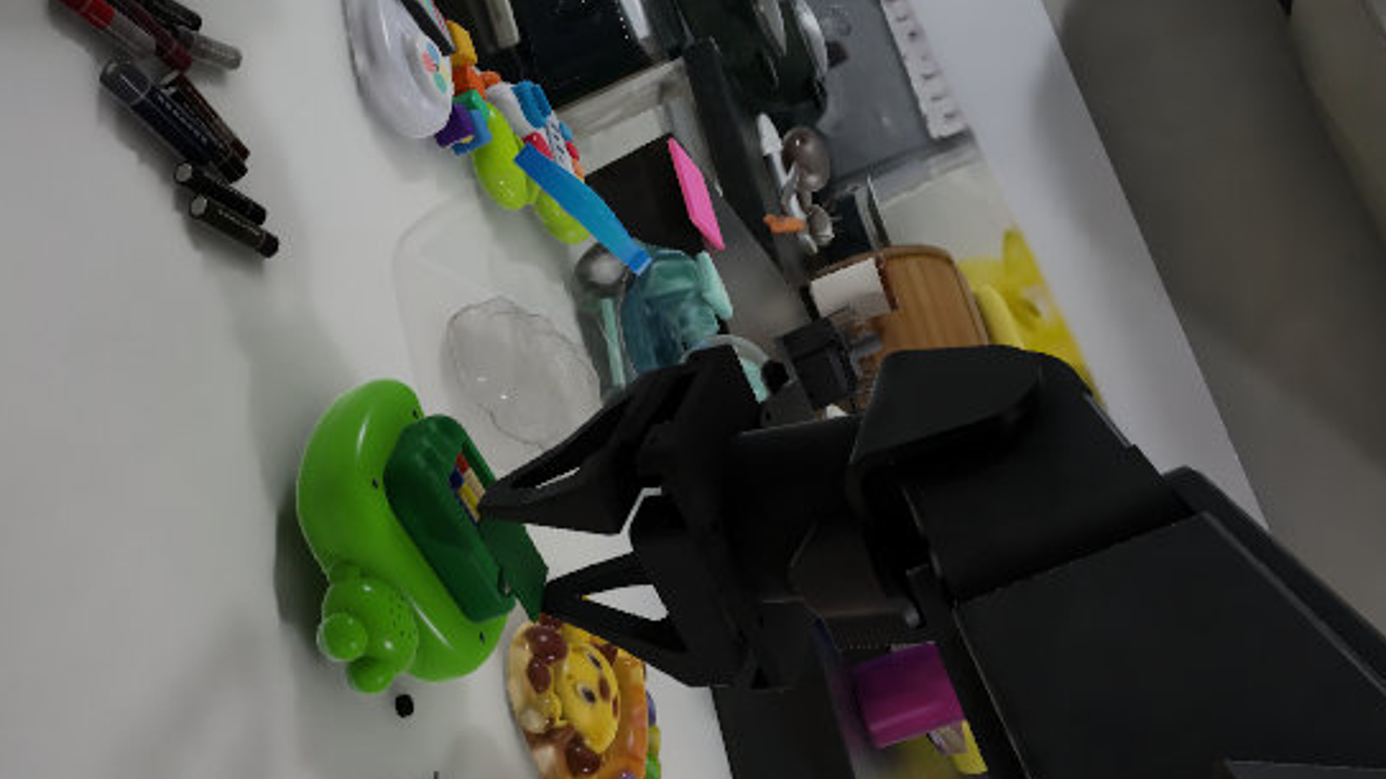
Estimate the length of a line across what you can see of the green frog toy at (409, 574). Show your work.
Physical size: about 12.4 cm
Opposite edges: (378, 378), (426, 681)
Size in pixels = sqrt((426 - 378)^2 + (681 - 378)^2) = 307 px
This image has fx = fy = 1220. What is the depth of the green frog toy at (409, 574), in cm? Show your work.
Distance = focal length * physical size / size in pixels = 1220 * 12.4 / 307 = 49.3 cm
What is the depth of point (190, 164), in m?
0.48
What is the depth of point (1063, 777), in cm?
21.7
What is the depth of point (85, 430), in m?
0.39
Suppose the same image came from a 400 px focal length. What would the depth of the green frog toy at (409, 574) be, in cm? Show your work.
Distance = focal length * physical size / size in pixels = 400 * 12.4 / 307 = 16.2 cm
